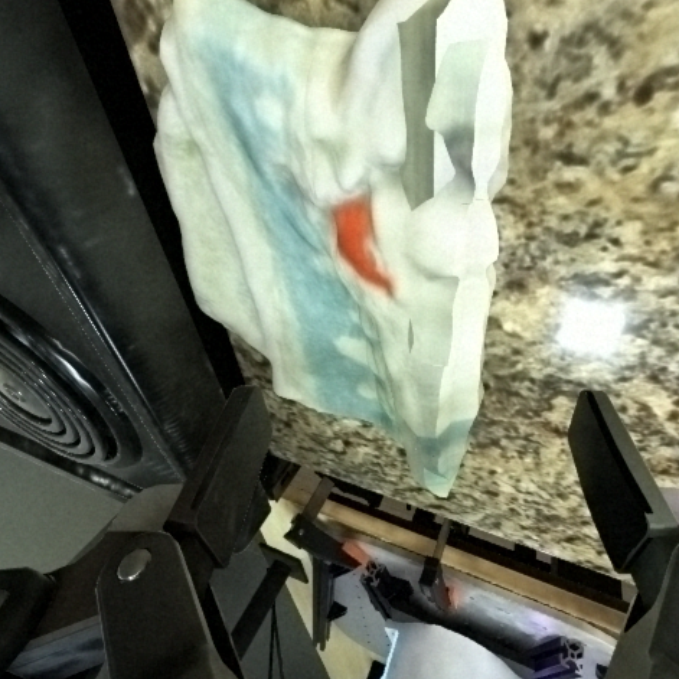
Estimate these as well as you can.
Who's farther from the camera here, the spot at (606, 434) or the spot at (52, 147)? The spot at (52, 147)
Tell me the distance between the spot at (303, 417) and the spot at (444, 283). 19.2 centimetres
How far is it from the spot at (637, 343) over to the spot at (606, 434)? 7.4 centimetres
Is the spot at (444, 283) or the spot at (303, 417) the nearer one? The spot at (444, 283)
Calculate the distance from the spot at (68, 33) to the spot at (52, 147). 4.2 centimetres
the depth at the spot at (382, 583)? 49.6 centimetres
